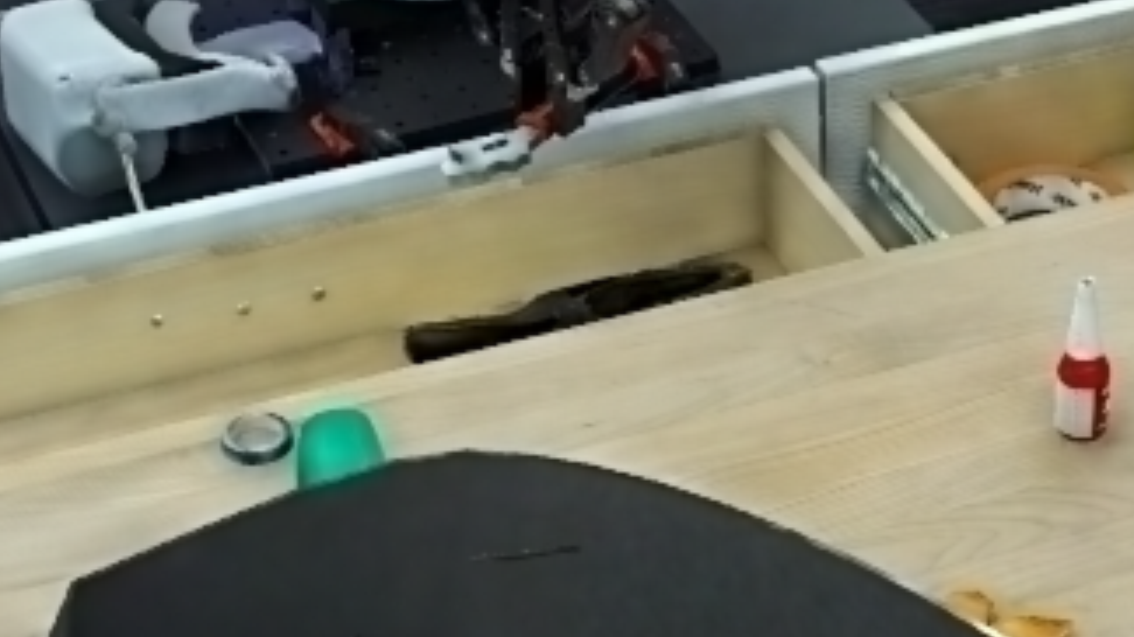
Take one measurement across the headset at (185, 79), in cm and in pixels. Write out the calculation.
Actual span ≈ 19.8 cm
Edge pixels: (14, 127), (321, 43)
Span in pixels = √((321 - 14)² + (127 - 43)²) = 318 px
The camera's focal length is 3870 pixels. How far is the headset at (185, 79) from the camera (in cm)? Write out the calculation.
Distance from the camera = focal length × actual span / span in pixels = 3870 × 19.8 / 318 = 241.0 cm
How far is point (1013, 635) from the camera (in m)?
1.815
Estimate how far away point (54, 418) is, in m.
2.254
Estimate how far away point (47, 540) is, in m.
1.892
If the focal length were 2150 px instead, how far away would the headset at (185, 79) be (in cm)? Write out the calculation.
Distance from the camera = focal length × actual span / span in pixels = 2150 × 19.8 / 318 = 133.9 cm
